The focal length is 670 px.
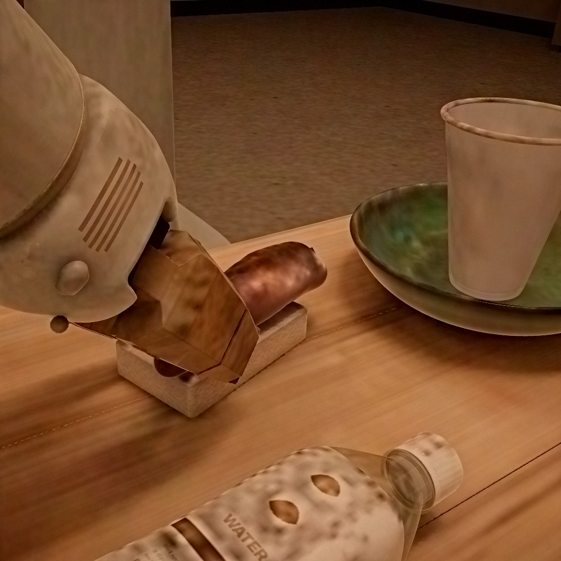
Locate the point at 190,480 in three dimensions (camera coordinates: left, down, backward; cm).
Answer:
(4.4, 9.7, -32.8)

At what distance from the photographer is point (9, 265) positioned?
0.681 ft

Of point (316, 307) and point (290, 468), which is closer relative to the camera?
point (290, 468)

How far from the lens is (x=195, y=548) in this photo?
0.23 meters

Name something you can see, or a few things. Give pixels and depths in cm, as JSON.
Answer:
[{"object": "translucent plastic cup", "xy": [502, 224], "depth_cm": 43.7}]

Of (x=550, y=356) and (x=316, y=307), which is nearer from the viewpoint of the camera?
(x=550, y=356)

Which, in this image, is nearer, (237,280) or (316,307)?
(237,280)

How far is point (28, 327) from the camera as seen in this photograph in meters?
0.44

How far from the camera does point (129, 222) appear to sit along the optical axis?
0.23m

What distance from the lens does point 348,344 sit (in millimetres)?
437

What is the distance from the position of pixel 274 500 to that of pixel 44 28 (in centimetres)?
63.0

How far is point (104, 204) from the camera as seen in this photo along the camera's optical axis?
216mm

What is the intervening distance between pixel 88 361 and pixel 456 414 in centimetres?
21.9

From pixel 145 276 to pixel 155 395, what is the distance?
138 mm

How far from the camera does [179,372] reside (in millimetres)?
348

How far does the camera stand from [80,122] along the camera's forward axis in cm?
20.6

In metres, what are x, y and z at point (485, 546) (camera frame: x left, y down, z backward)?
(-0.091, 0.119, -0.301)

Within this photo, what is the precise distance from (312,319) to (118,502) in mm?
193
